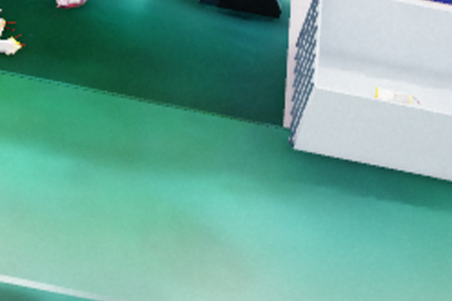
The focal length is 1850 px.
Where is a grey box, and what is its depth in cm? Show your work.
Position in the image: (447, 89)
Edge pixels: (381, 166), (414, 3)
Size in the image = √((414 - 381)² + (166 - 3)²) = 166 px
True size ≈ 25.3 cm
Depth = focal length · true size / size in the image = 1850 · 25.3 / 166 = 282.0 cm
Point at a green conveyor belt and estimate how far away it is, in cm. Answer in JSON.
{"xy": [198, 182], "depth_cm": 268.3}
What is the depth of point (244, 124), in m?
2.765
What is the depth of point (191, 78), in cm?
280.8
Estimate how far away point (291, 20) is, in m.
2.914
